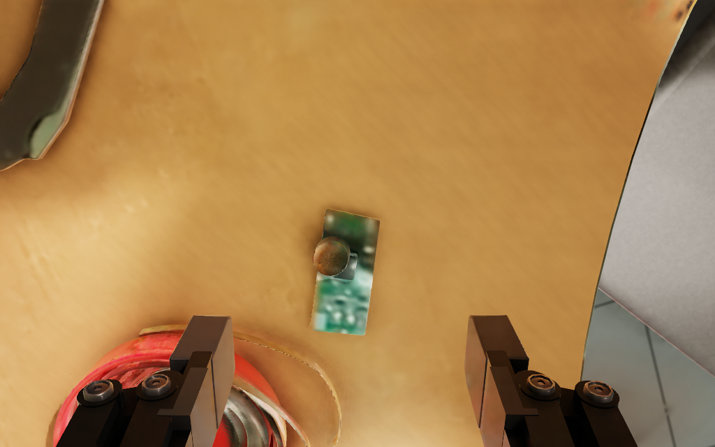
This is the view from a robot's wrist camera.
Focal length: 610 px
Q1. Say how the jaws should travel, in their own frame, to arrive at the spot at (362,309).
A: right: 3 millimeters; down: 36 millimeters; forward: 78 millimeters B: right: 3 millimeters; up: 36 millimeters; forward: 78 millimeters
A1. A: right: 3 millimeters; down: 36 millimeters; forward: 78 millimeters

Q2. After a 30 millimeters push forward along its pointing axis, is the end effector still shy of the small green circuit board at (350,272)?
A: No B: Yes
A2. B: Yes

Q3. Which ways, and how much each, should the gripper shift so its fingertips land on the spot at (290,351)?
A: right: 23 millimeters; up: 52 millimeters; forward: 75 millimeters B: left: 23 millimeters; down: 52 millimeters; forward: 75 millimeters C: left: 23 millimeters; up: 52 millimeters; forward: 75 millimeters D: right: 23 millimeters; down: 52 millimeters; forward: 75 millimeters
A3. B: left: 23 millimeters; down: 52 millimeters; forward: 75 millimeters

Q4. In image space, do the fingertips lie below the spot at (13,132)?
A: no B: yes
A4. B: yes

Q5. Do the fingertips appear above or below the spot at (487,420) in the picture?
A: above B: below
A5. A: above

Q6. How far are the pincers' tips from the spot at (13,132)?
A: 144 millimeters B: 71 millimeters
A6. A: 144 millimeters

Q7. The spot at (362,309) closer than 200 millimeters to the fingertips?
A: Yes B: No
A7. A: Yes

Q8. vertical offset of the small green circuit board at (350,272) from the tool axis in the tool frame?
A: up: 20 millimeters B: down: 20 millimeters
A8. B: down: 20 millimeters

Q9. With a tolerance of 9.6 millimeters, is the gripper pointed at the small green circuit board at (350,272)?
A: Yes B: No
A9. B: No

